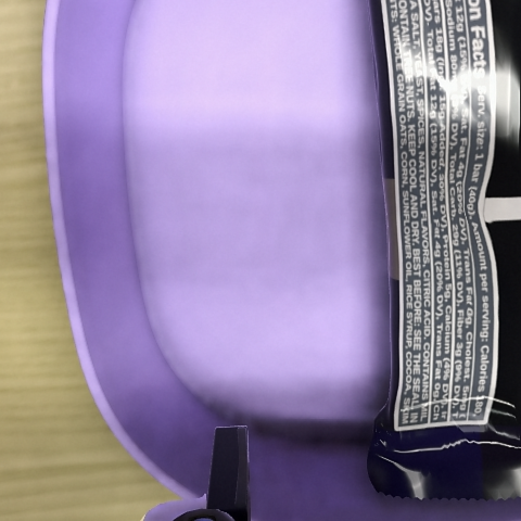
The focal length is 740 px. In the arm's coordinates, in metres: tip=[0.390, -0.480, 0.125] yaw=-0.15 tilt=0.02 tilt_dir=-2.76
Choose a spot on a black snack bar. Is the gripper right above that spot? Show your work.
Black snack bar: at (472, 317)
Going straight down, the gripper lands at: (363, 379)
Gap right in the image ≈ 0.026 m
Gap up in the image ≈ 0.024 m
Image right, in the arm's axes = (cos(yaw), sin(yaw)) = (cos(-0.15), sin(-0.15)) = (0.989, -0.149)
Image up, in the arm's axes = (-sin(yaw), cos(yaw)) = (0.149, 0.989)
Move = gap right × image right + gap up × image up = 0.026 × (0.989, -0.149) + 0.024 × (0.149, 0.989) = (0.029, 0.020) m
Goal = tip + move = (0.390, -0.480) + (0.029, 0.020) = (0.419, -0.460) m
Distance to move = √(0.029² + 0.020²) = 0.035 m
Lined up (within 0.02 m)? 0.035 ≥ 0.02, so no
